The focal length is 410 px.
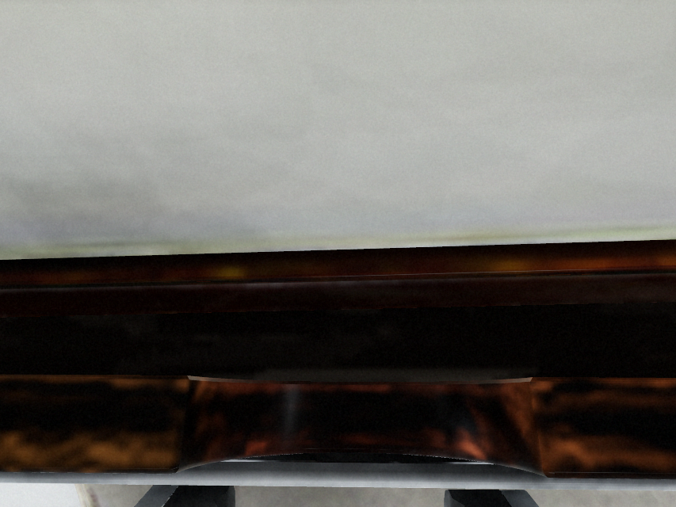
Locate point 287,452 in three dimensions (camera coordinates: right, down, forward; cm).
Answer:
(-0.8, 3.0, 6.2)

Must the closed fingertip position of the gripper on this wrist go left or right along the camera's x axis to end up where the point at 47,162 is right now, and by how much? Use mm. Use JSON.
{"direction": "left", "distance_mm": 20}

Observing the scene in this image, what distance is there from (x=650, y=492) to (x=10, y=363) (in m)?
0.29

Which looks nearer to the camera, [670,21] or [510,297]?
[670,21]

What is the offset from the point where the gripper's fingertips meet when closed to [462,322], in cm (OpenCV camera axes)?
(3.6, -3.3, 3.7)

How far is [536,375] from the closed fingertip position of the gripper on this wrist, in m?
0.07

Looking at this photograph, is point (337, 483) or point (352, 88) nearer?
point (352, 88)

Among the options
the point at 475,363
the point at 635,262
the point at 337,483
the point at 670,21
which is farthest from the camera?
the point at 475,363

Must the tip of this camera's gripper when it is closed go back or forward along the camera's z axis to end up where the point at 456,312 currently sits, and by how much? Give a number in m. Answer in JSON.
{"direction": "forward", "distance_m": 0.038}

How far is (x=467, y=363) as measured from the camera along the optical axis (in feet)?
0.37

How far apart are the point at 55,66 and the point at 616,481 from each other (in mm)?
82

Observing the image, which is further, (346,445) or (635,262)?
(346,445)

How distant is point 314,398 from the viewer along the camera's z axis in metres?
0.07

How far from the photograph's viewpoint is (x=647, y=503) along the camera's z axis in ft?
0.70

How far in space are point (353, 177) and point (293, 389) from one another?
4.4 cm

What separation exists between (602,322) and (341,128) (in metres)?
0.12

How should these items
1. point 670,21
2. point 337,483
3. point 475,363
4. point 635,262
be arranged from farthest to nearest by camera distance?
point 475,363, point 337,483, point 635,262, point 670,21

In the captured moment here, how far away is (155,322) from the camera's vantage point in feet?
0.39

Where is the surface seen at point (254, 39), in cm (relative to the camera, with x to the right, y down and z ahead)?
(-0.4, -1.1, 2.1)

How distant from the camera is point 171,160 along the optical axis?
0.03 meters

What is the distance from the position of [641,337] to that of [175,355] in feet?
0.43

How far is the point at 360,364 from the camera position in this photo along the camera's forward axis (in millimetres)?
114

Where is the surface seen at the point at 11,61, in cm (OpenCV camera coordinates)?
(-1.8, -1.0, 2.2)

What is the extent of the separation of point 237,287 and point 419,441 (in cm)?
3.9

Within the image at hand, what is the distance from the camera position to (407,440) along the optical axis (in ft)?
0.20

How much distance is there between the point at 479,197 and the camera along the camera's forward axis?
33 millimetres

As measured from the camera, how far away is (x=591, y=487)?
6.1cm
